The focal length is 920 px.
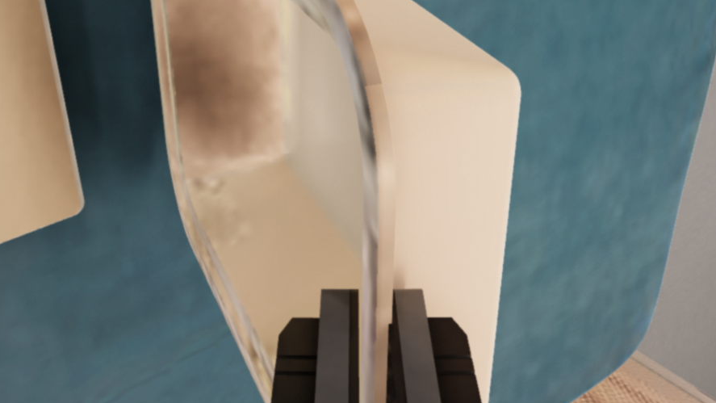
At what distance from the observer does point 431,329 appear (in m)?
0.16

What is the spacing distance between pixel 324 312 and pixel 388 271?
1.5 cm

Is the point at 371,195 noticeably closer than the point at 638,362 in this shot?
Yes

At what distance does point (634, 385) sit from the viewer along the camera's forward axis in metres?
0.99

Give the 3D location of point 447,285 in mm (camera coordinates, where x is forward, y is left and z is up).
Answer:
(178, -17, -16)

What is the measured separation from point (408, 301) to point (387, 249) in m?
0.02

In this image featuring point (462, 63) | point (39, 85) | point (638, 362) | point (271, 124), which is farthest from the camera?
point (638, 362)

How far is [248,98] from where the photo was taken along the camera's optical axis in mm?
310

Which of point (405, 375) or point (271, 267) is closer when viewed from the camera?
point (405, 375)

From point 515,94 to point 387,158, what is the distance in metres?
0.04

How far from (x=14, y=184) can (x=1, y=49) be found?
4.1 centimetres

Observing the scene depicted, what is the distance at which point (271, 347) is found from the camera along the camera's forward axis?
0.816ft

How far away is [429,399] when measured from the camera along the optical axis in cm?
13.7

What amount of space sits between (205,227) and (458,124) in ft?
0.52

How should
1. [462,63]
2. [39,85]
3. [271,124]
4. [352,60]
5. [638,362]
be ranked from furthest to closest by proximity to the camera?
[638,362] → [271,124] → [39,85] → [462,63] → [352,60]

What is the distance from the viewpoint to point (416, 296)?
16.0 cm

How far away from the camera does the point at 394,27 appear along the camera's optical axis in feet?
0.56

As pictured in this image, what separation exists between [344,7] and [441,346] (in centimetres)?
5.8

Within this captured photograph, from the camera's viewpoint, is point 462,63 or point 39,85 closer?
point 462,63

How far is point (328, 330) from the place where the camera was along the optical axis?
0.495ft

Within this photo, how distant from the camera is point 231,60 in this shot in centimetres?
30.3

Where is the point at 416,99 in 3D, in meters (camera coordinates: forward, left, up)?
(0.155, -0.010, 0.017)

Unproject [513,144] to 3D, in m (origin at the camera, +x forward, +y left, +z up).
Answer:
(0.175, -0.029, 0.011)
